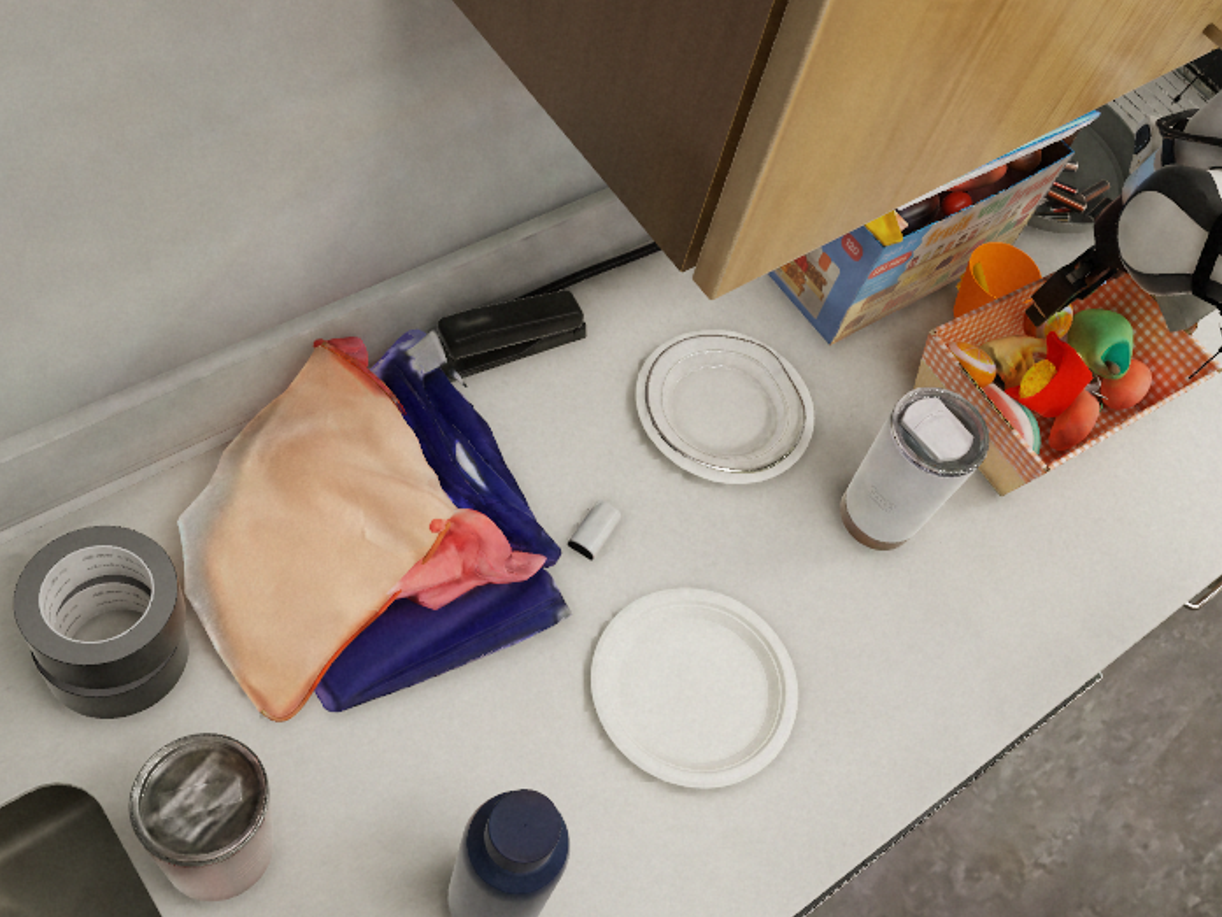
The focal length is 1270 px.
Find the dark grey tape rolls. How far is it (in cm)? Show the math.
Location: (141, 553)
Opposite edges: (74, 531), (125, 685)
Size in pixels = √((125 - 74)² + (685 - 531)²) = 162 px
True size ≈ 12.2 cm
Depth = focal length · true size / size in pixels = 1270 · 12.2 / 162 = 95.6 cm
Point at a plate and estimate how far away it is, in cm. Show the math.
Location: (689, 398)
Opposite edges: (645, 404), (804, 404)
Size in pixels = 804 - 645 = 159 px
True size ≈ 16.1 cm
Depth = focal length · true size / size in pixels = 1270 · 16.1 / 159 = 128.6 cm
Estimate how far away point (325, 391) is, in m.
1.09
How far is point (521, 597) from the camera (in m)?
1.08
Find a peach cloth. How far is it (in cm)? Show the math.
Location: (335, 491)
Opposite edges: (211, 639), (406, 412)
Size in pixels = √((406 - 211)² + (639 - 412)²) = 299 px
True size ≈ 24.6 cm
Depth = focal length · true size / size in pixels = 1270 · 24.6 / 299 = 104.5 cm
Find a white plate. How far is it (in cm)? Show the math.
Location: (735, 702)
Opposite edges: (619, 612), (768, 762)
Size in pixels = √((768 - 619)² + (762 - 612)²) = 211 px
True size ≈ 17.9 cm
Depth = focal length · true size / size in pixels = 1270 · 17.9 / 211 = 107.7 cm
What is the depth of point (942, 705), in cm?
113.5
